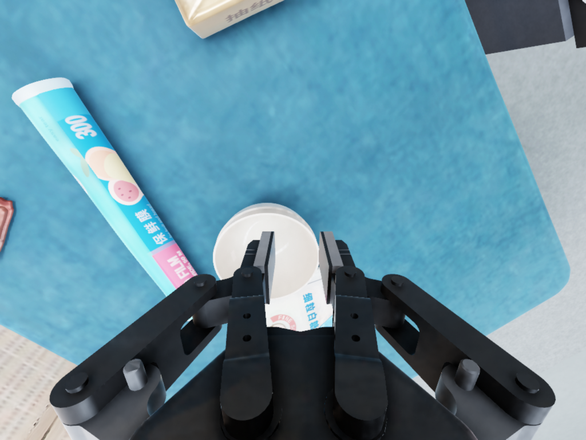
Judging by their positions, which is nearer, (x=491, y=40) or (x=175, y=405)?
(x=175, y=405)

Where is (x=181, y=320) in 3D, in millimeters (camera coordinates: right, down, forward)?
(-39, 35, 98)

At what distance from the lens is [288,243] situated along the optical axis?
37.2cm

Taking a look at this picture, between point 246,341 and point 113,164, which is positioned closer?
point 246,341

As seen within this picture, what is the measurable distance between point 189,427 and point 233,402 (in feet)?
0.046

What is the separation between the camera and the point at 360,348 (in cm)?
7.9

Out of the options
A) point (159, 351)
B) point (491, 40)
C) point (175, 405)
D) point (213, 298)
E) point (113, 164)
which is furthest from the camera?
point (491, 40)

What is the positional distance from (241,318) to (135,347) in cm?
3.3

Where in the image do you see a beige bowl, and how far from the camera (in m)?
[259,207], 0.303 m

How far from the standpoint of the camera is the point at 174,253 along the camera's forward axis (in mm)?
347

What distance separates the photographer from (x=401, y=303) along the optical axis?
0.105 meters

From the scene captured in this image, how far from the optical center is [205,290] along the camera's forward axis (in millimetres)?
110

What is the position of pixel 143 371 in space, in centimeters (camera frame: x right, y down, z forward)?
(-4.3, 4.4, 8.1)

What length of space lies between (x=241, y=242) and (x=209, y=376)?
28.8 centimetres

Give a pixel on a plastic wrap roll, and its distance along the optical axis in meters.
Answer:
(94, 175), 0.286 meters

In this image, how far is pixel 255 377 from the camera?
0.068 meters

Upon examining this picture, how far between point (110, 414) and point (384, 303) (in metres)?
0.095

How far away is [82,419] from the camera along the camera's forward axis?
0.072 meters

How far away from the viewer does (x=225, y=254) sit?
1.114 ft
